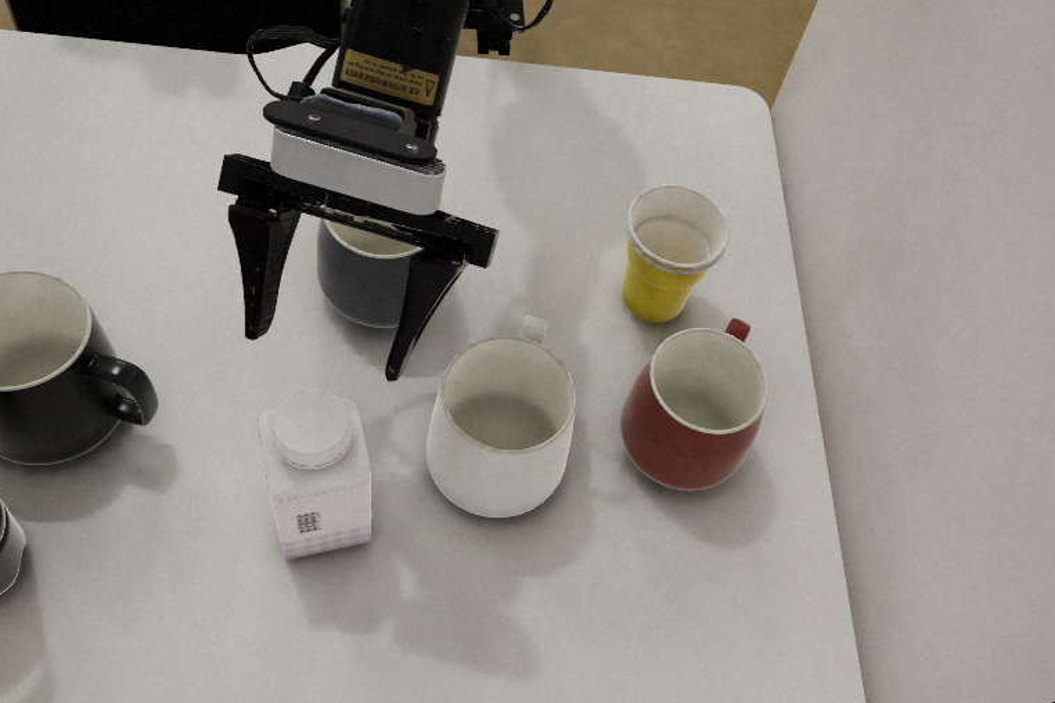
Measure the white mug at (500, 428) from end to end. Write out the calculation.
Physical size ≈ 13.1 cm
Edge pixels: (483, 516), (523, 316)
Size in pixels = √((523 - 483)² + (516 - 316)²) = 204 px
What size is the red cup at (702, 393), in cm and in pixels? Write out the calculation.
Physical size ≈ 12.5 cm
Edge pixels: (658, 482), (739, 319)
Size in pixels = √((739 - 658)² + (482 - 319)²) = 182 px
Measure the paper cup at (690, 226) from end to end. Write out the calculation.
Physical size ≈ 7.3 cm
Edge pixels: (628, 226), (728, 226)
Size in pixels = 728 - 628 = 100 px
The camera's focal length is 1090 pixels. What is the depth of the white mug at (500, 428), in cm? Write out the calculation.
Distance from the camera = focal length · physical size / size in pixels = 1090 · 13.1 / 204 = 70.0 cm
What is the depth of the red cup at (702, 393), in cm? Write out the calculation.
Distance from the camera = focal length · physical size / size in pixels = 1090 · 12.5 / 182 = 74.9 cm
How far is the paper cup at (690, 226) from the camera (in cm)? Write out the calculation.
Distance from the camera = focal length · physical size / size in pixels = 1090 · 7.3 / 100 = 79.6 cm
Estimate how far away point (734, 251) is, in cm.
87.3
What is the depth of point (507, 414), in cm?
75.1
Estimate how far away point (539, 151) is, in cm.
88.9
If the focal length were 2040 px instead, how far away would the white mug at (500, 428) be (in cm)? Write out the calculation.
Distance from the camera = focal length · physical size / size in pixels = 2040 · 13.1 / 204 = 131.0 cm
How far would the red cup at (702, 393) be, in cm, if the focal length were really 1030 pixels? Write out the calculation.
Distance from the camera = focal length · physical size / size in pixels = 1030 · 12.5 / 182 = 70.7 cm
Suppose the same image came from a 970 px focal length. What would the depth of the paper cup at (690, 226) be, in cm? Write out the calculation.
Distance from the camera = focal length · physical size / size in pixels = 970 · 7.3 / 100 = 70.8 cm
